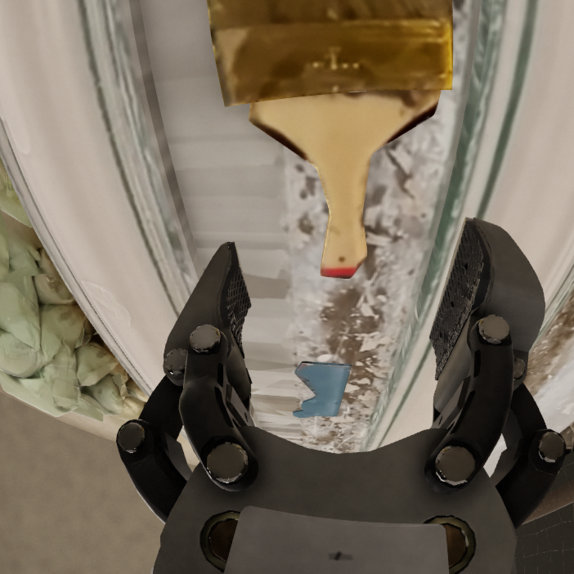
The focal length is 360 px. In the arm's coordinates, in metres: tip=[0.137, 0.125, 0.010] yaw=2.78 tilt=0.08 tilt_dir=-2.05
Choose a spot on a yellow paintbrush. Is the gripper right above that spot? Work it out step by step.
Yellow paintbrush: at (303, 32)
Going straight down, the gripper lands at: (343, 175)
Gap right in the picture ≈ -0.014 m
Gap up in the picture ≈ 0.068 m
Picture right, in the arm's axes = (cos(yaw), sin(yaw)) = (cos(2.78), sin(2.78)) = (-0.935, 0.354)
Picture up, in the arm's axes = (-sin(yaw), cos(yaw)) = (-0.354, -0.935)
Move = gap right × picture right + gap up × picture up = -0.014 × (-0.935, 0.354) + 0.068 × (-0.354, -0.935) = (-0.011, -0.069) m
Goal = tip + move = (0.137, 0.125) + (-0.011, -0.069) = (0.126, 0.056) m
Length of the move = √((-0.011)² + (-0.069)²) = 0.070 m
Lined up (within 0.02 m)? 0.070 ≥ 0.02, so no
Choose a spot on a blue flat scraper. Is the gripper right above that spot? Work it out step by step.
Blue flat scraper: at (330, 374)
Going straight down, the gripper lands at: (343, 175)
Gap right in the picture ≈ -0.012 m
Gap up in the picture ≈ -0.205 m
Picture right, in the arm's axes = (cos(yaw), sin(yaw)) = (cos(2.78), sin(2.78)) = (-0.935, 0.354)
Picture up, in the arm's axes = (-sin(yaw), cos(yaw)) = (-0.354, -0.935)
Move = gap right × picture right + gap up × picture up = -0.012 × (-0.935, 0.354) + (-0.205) × (-0.354, -0.935) = (0.084, 0.187) m
Goal = tip + move = (0.137, 0.125) + (0.084, 0.187) = (0.221, 0.312) m
Length of the move = √(0.084² + 0.187²) = 0.205 m
Lined up (within 0.02 m)? 0.205 ≥ 0.02, so no
